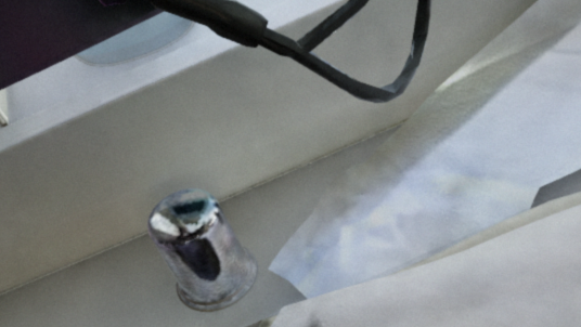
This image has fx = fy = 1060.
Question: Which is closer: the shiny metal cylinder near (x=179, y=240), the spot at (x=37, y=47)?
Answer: spot at (x=37, y=47)

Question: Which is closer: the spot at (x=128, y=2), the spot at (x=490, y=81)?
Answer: spot at (x=128, y=2)

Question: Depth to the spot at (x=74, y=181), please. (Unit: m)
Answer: 0.611

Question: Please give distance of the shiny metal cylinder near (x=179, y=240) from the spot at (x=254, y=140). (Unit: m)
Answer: 0.095

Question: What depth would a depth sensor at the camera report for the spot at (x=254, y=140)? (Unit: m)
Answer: 0.621

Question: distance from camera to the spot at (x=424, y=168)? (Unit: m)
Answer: 0.553

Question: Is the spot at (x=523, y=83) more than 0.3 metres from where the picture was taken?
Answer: yes

